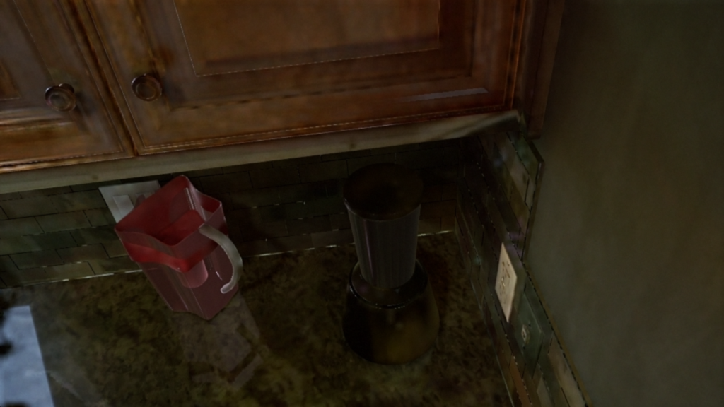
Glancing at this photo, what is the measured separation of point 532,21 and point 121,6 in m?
0.440

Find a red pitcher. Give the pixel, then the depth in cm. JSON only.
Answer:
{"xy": [182, 246], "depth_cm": 95.3}

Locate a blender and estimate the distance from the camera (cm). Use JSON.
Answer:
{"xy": [387, 230], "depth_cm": 82.8}

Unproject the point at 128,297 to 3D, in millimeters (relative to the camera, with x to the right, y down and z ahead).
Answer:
(-506, 205, 1176)

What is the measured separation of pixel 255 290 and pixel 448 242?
1.448 feet

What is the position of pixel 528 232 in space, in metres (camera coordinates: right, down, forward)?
(0.232, 0.041, 0.755)

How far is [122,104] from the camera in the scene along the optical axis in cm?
61.7

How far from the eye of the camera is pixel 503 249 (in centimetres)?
87.2

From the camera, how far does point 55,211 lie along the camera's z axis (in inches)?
43.32

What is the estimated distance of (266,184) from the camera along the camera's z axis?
111.3 cm

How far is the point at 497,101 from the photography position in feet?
2.185

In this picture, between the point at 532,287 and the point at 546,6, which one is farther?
the point at 532,287

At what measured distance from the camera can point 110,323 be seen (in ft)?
3.694

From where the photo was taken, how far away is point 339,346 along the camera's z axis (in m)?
1.046

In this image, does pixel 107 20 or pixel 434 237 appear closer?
pixel 107 20

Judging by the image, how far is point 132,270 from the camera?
4.044 ft

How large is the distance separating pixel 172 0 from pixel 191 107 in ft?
0.417

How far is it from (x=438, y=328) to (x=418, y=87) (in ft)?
1.820

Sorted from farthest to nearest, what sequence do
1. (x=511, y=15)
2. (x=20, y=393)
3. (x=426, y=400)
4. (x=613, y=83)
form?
1. (x=20, y=393)
2. (x=426, y=400)
3. (x=511, y=15)
4. (x=613, y=83)
